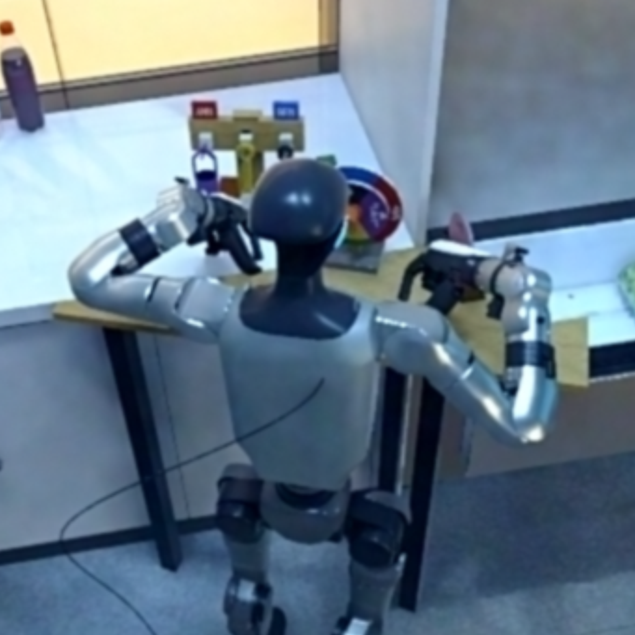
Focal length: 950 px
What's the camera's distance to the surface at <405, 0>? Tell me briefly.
Close to 1.54 metres.

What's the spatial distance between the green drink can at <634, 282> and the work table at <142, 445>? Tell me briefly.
roughly 1.01 metres

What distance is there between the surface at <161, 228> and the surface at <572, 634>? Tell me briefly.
My estimate is 1.35 metres.

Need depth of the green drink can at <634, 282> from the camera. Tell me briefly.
I'd estimate 1.89 metres.

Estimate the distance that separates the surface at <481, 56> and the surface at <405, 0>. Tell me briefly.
roughly 0.15 metres

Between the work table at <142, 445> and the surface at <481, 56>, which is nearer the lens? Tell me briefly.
The surface at <481, 56> is closer to the camera.

